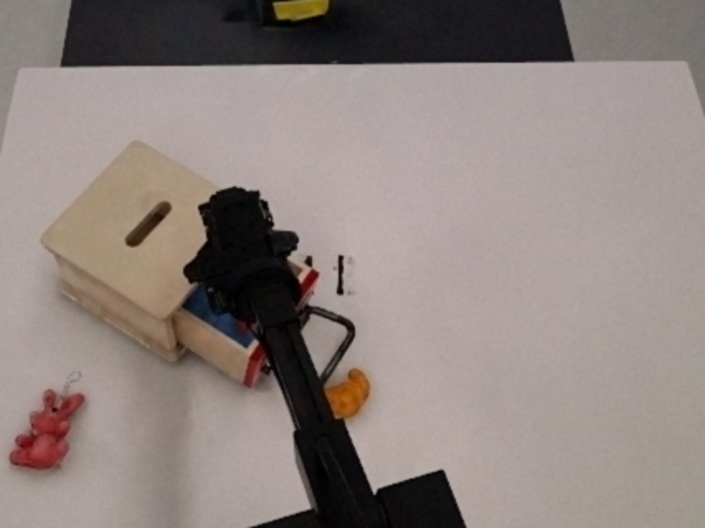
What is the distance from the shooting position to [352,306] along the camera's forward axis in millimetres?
879

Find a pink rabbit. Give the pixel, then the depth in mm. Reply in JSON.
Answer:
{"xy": [45, 431], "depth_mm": 754}

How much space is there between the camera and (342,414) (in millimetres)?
804

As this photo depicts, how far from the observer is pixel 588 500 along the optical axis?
2.653ft

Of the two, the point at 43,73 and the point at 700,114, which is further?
the point at 700,114

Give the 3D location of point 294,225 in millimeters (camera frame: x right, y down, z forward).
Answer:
(-67, -45, 919)

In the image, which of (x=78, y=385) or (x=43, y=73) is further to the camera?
(x=43, y=73)

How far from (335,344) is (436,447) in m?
0.150

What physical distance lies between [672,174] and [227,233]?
0.688m

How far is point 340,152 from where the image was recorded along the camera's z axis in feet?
3.197

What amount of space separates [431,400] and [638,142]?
45.2 cm

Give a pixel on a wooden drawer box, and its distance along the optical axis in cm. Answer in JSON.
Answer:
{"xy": [129, 205], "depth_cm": 78.0}

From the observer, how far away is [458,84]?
1.045 m

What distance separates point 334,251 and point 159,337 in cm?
22.5

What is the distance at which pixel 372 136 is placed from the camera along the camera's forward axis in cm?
99.1

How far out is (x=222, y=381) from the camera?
822 mm

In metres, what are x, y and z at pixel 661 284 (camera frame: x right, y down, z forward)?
(0.354, 0.024, 0.936)

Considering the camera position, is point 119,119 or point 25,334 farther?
point 119,119

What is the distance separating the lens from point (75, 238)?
756 mm
